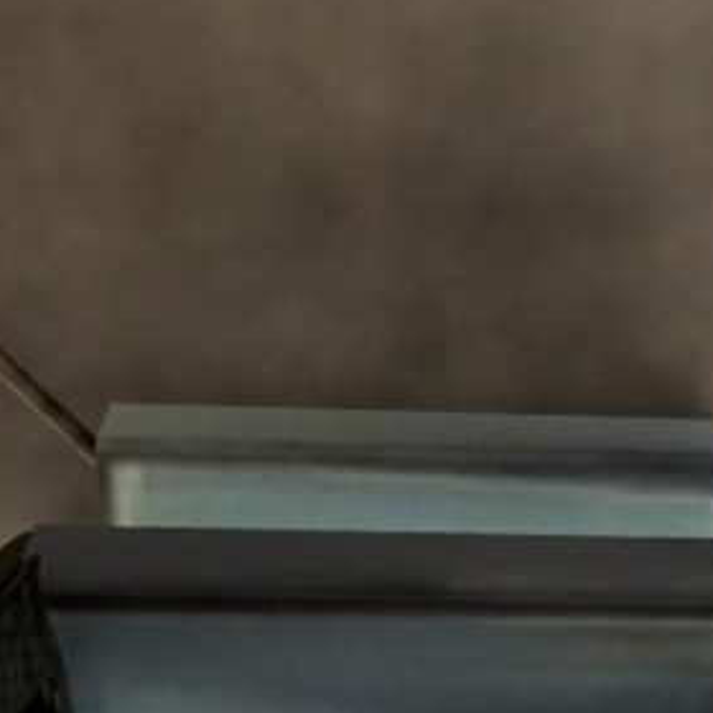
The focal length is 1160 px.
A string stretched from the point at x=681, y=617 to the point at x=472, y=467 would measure 23 millimeters.
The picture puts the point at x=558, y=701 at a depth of 98 millimeters.
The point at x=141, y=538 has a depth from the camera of 97 millimeters.
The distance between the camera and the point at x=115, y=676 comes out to 99 millimeters.
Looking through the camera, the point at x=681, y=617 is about 92 millimeters away.
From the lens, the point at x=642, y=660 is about 95 millimeters away.
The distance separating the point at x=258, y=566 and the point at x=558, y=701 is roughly 28 millimeters.
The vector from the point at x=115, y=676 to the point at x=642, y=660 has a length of 44 millimeters.
